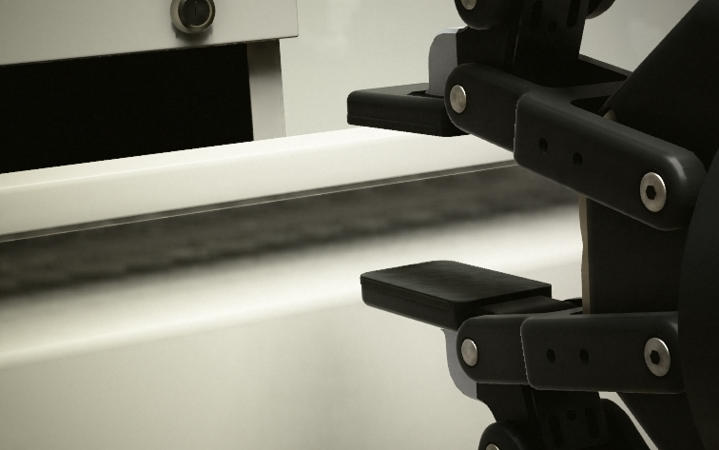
how far away is the spot at 584,436 from the camera in this shot
No need to be exact. Spell it out. Answer: Thirty-one centimetres.
how far away is the spot at 438,179 from the camera in this shot
No need to be exact. Spell it out. Answer: Forty-three centimetres.
how far away is the spot at 114,161 from the camera in this shot
No need to be exact. Spell it out. Answer: Thirty-eight centimetres.
how far away is the spot at 149,121 from the camera in this shot
No need to be exact. Spell it out. Answer: Eighty-five centimetres.
how far away is the spot at 242,343 from the camera in this shot
No need to be exact. Spell it out. Answer: Thirty-nine centimetres.
how far away is the spot at 204,244 from the camera in this shot
No need to be exact. Spell it out. Answer: Forty centimetres.
Estimate the distance from the camera to the spot at 372,107. No need to be exact. Spell it out. Answer: Thirty-four centimetres.
